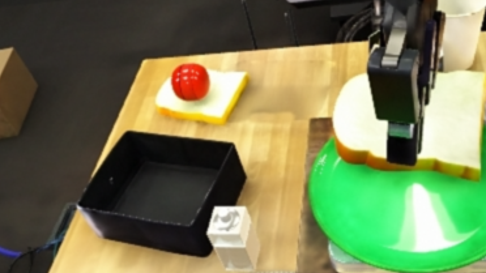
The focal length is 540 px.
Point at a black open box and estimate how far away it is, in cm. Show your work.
Location: (162, 171)
Edges: (150, 247), (173, 136)
Apparent size = √((173 - 150)² + (247 - 136)²) = 113 px
Real size ≈ 15.0 cm
Depth = focal length × real size / apparent size = 540 × 15.0 / 113 = 71.7 cm
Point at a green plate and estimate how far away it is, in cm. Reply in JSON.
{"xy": [367, 214], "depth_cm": 44.5}
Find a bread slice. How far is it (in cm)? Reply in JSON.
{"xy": [222, 86], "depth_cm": 85.7}
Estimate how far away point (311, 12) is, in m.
2.299
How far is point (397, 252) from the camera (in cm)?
41.7
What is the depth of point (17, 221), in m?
1.757
